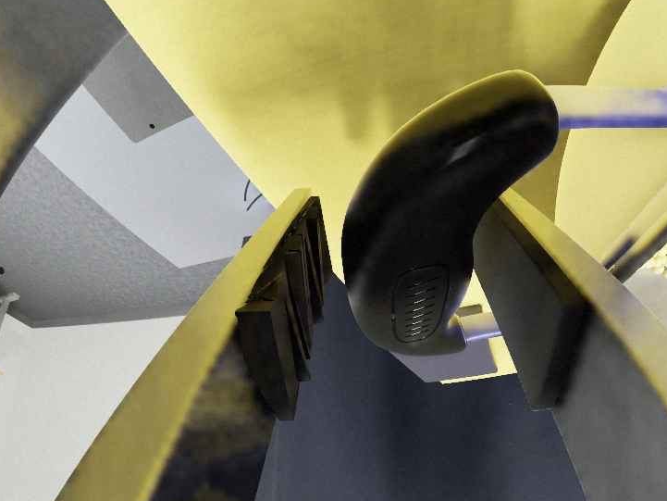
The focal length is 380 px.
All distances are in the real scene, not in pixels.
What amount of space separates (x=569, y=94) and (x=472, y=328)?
0.074m

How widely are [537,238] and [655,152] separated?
0.029 meters

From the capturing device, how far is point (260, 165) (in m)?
0.152

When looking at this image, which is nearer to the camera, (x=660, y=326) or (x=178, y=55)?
(x=660, y=326)

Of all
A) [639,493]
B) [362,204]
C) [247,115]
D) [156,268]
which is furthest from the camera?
[156,268]

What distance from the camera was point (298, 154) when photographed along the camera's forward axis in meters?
0.145

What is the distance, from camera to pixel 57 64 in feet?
0.420

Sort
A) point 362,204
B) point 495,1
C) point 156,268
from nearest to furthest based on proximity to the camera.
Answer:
1. point 362,204
2. point 495,1
3. point 156,268

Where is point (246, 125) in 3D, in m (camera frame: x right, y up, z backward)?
(-0.033, 0.046, -0.134)

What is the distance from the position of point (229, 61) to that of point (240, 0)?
0.074 ft

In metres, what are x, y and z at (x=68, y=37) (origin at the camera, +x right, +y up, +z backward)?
(-0.131, 0.097, -0.132)

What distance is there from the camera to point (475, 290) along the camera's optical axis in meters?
0.233

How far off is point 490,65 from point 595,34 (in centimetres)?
3.8

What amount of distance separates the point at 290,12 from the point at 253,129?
49 millimetres

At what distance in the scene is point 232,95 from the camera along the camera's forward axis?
123mm

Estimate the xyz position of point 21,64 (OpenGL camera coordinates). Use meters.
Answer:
(-0.136, 0.074, -0.110)

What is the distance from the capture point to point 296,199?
7.6 centimetres

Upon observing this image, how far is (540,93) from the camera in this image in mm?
33

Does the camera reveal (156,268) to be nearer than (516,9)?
No

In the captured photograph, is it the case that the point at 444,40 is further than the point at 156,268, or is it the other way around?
the point at 156,268

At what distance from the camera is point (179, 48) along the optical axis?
107 millimetres

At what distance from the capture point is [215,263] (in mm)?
1746

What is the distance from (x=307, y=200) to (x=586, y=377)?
61 mm
